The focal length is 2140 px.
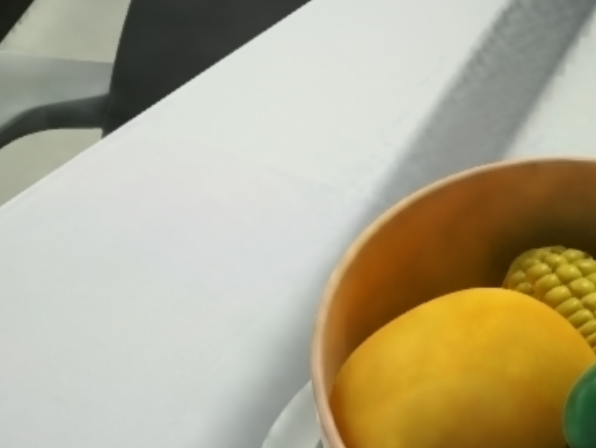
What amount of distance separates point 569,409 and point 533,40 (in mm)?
234

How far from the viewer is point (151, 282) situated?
59.6cm

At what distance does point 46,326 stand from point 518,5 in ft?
0.603

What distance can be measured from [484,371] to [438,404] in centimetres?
1.2

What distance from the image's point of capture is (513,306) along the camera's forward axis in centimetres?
46.5

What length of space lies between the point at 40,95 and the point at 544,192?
47.8 centimetres

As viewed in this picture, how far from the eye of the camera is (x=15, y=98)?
3.159ft

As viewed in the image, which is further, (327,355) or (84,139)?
(84,139)

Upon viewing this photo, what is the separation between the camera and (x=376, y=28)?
0.658 m

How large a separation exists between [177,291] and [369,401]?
5.60 inches

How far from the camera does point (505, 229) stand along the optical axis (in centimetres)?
52.6

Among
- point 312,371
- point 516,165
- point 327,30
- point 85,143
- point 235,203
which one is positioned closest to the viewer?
point 312,371

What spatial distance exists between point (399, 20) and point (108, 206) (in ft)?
0.371

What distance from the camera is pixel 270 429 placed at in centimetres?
56.4

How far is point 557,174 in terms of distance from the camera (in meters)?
0.515

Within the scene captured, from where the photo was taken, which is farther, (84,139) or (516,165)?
(84,139)

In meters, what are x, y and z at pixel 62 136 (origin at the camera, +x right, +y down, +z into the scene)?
(-0.200, -0.074, 1.821)

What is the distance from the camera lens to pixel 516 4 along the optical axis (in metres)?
0.664

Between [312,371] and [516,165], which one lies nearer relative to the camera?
[312,371]

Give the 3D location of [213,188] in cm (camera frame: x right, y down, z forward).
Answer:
(-2.4, -1.0, 61.8)

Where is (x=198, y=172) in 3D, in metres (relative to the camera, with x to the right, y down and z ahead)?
(-0.029, -0.015, 0.622)

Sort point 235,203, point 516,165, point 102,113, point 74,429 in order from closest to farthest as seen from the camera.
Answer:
point 516,165, point 74,429, point 235,203, point 102,113

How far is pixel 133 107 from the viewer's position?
95.1 centimetres
